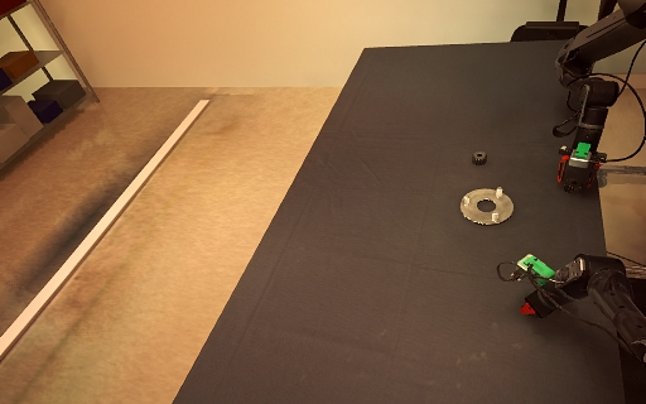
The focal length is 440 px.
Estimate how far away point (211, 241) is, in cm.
263.5
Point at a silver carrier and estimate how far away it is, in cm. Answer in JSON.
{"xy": [471, 201], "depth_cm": 124.0}
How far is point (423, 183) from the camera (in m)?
1.341
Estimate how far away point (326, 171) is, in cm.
147.5
